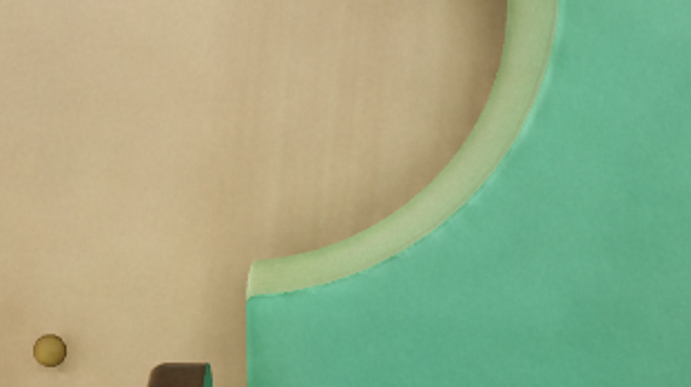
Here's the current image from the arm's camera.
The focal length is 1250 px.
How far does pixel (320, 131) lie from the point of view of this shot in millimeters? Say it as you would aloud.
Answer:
one hundred ninety-four millimetres
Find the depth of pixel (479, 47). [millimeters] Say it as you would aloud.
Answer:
one hundred ninety-five millimetres
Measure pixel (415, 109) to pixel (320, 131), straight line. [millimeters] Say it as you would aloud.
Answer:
fifteen millimetres
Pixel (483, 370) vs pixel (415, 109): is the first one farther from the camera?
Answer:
no
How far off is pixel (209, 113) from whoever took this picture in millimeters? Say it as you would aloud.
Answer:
one hundred ninety-four millimetres
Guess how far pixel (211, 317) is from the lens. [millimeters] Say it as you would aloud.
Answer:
one hundred ninety-six millimetres
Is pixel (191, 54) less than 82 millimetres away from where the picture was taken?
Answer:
no
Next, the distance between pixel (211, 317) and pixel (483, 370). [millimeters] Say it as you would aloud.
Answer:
fifty-two millimetres
